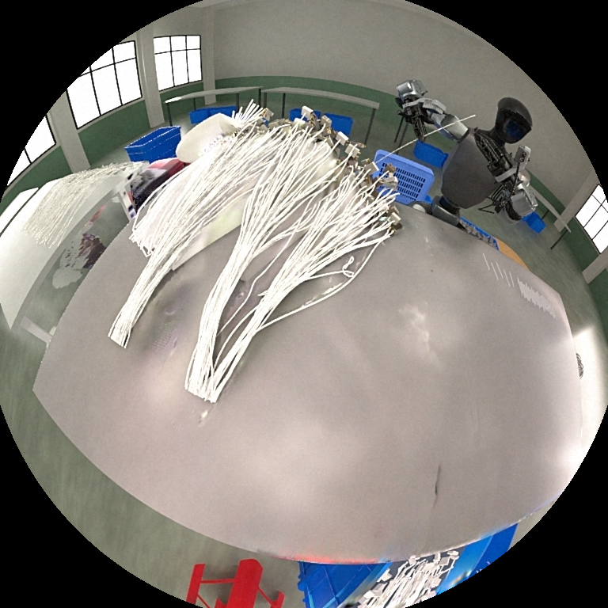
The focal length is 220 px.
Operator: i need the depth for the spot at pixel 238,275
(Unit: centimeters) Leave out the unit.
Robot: 37.5
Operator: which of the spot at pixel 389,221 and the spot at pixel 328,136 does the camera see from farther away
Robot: spot at pixel 389,221
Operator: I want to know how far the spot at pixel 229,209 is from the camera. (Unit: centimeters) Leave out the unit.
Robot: 47.2
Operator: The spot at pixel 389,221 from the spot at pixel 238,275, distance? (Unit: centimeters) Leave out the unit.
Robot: 42.4
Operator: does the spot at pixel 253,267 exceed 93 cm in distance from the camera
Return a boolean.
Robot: false
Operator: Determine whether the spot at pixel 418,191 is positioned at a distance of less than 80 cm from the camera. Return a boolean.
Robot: false
